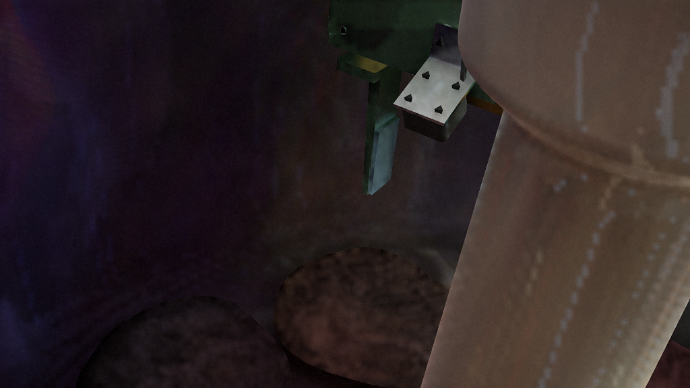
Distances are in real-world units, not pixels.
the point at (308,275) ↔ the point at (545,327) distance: 29 cm.
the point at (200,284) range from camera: 48 cm.
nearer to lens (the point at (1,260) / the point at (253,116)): The point at (1,260).
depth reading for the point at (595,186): 16 cm.
